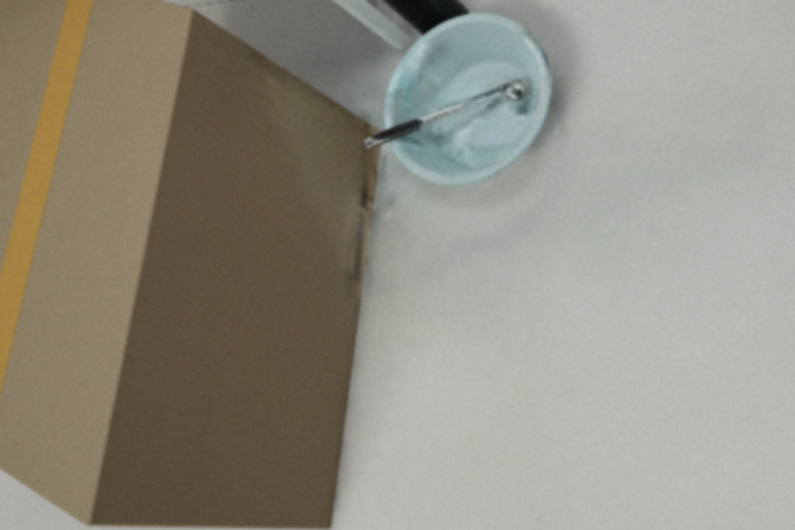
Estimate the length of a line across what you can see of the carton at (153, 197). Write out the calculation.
Real size ≈ 56.4 cm
Opposite edges: (110, 526), (179, 4)
Size in the image = √((179 − 110)² + (526 − 4)²) = 527 px
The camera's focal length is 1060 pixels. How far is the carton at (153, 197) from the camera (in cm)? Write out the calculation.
Distance = focal length × real size / size in the image = 1060 × 56.4 / 527 = 113.4 cm
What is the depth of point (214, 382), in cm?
121.8
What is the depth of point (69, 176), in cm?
121.1
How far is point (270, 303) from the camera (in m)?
1.320
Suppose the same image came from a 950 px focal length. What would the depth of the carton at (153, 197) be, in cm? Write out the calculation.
Distance = focal length × real size / size in the image = 950 × 56.4 / 527 = 101.7 cm
